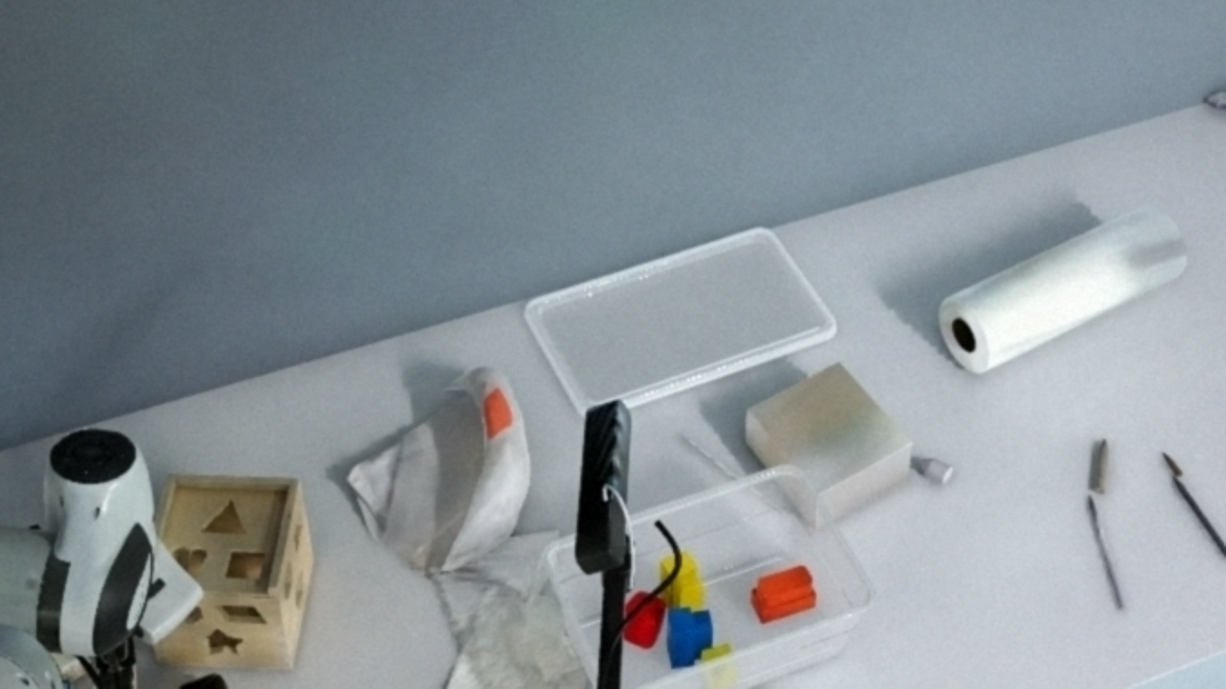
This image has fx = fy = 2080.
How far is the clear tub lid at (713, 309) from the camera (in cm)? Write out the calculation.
Real size ≈ 34.2 cm
Edges: (549, 364), (805, 279)
Size in pixels = √((805 − 549)² + (364 − 279)²) = 270 px
Depth = focal length × real size / size in pixels = 2080 × 34.2 / 270 = 263.5 cm
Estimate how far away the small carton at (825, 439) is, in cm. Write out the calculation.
Real size ≈ 16.0 cm
Edges: (782, 391), (876, 496)
Size in pixels = √((876 − 782)² + (496 − 391)²) = 141 px
Depth = focal length × real size / size in pixels = 2080 × 16.0 / 141 = 236.0 cm
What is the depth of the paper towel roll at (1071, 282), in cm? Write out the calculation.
Real size ≈ 32.6 cm
Edges: (946, 344), (1179, 230)
Size in pixels = √((1179 − 946)² + (344 − 230)²) = 259 px
Depth = focal length × real size / size in pixels = 2080 × 32.6 / 259 = 261.8 cm
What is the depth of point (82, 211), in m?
2.191
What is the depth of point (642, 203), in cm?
253.8
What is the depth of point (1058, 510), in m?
2.346
